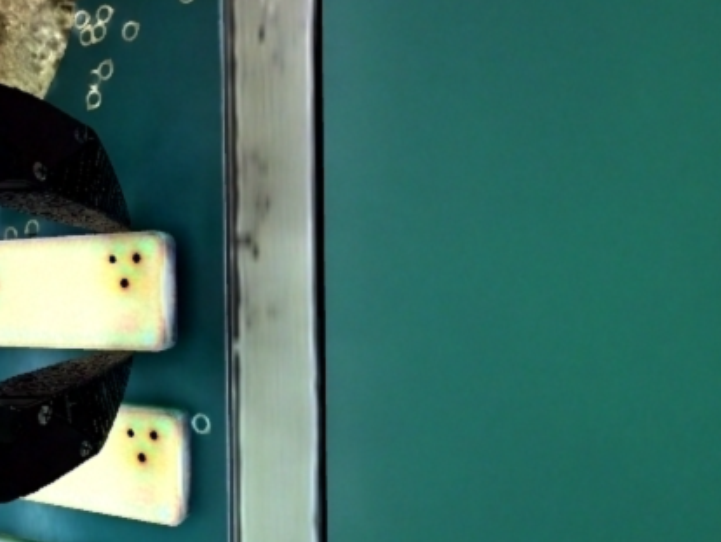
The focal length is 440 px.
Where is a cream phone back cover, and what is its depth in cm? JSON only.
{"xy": [110, 305], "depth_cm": 18.4}
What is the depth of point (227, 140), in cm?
18.3
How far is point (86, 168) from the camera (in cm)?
14.1
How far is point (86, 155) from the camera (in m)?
0.143
